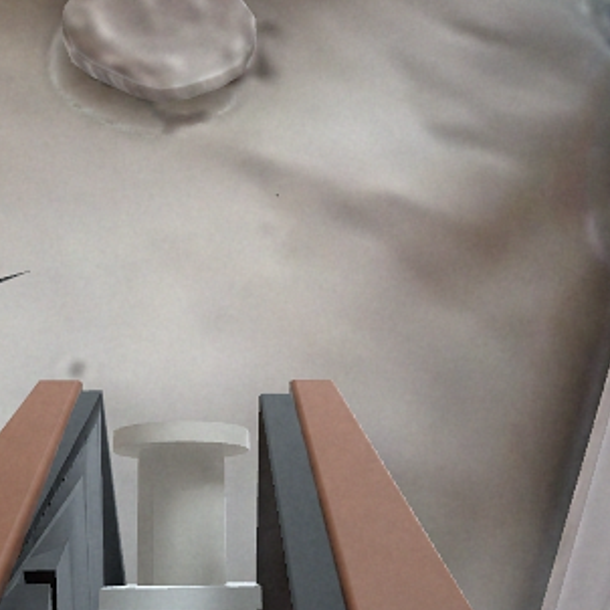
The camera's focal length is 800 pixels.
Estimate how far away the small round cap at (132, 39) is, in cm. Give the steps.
Physical size ~ 3.3 cm
Edges: (63, 39), (256, 39)
Size in the image = 256 - 63 = 193 px
Distance from the camera = focal length * physical size / size in the image = 800 * 3.3 / 193 = 13.7 cm
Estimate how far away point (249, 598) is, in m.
0.073
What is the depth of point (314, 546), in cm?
5.2
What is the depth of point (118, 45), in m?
0.139
